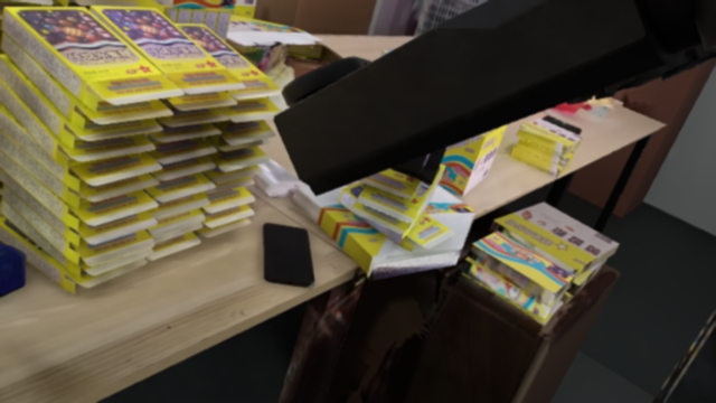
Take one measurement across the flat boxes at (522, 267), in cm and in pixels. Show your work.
True size ≈ 20.8 cm
Opposite edges: (476, 241), (564, 292)
Size in the image = sqrt((564 - 476)^2 + (292 - 241)^2) = 102 px
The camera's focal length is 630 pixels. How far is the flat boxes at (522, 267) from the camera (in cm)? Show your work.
Depth = focal length * true size / size in the image = 630 * 20.8 / 102 = 128.5 cm
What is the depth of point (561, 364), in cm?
161.9
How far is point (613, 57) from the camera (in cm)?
37.8
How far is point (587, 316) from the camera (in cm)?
156.6
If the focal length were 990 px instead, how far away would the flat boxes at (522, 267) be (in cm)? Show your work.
Depth = focal length * true size / size in the image = 990 * 20.8 / 102 = 201.9 cm
